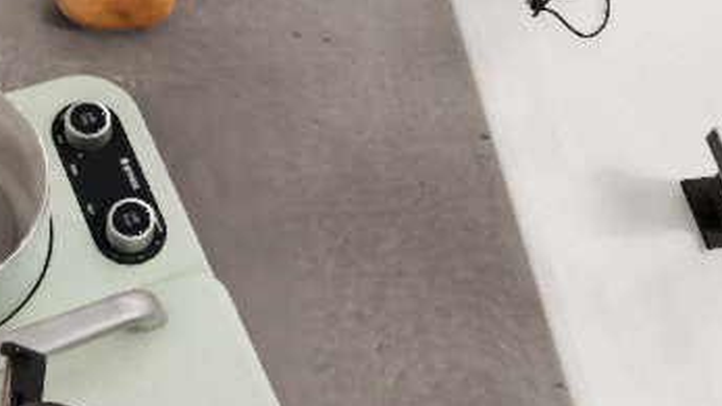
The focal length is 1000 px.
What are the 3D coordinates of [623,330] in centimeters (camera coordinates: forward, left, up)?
(82.0, -21.0, -10.2)

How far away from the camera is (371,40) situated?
890 millimetres

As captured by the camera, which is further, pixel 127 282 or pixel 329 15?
pixel 329 15

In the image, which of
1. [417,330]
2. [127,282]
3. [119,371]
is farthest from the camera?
[417,330]

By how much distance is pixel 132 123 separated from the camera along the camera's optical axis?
28.82 inches

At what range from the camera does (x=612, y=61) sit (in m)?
0.940

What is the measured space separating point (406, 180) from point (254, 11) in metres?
0.202

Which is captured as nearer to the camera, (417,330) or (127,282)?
(127,282)

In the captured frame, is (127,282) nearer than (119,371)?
No

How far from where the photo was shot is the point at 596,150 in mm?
892

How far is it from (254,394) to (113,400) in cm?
8.8

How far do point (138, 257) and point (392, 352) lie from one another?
20.9cm

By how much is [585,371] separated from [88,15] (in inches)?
19.22

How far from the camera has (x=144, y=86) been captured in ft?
2.667

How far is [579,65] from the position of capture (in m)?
0.930

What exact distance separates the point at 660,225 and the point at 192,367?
44.4 cm

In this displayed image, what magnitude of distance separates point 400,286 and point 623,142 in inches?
10.18

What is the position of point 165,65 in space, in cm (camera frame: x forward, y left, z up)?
(82.6, 16.3, 11.5)

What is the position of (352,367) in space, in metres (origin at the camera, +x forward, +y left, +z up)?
(0.752, 0.007, -0.123)

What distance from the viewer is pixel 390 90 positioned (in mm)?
871

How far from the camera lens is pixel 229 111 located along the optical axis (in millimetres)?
822

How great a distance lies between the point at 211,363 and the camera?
24.95 inches

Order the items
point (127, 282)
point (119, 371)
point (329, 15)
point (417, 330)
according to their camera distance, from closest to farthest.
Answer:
point (119, 371) → point (127, 282) → point (417, 330) → point (329, 15)
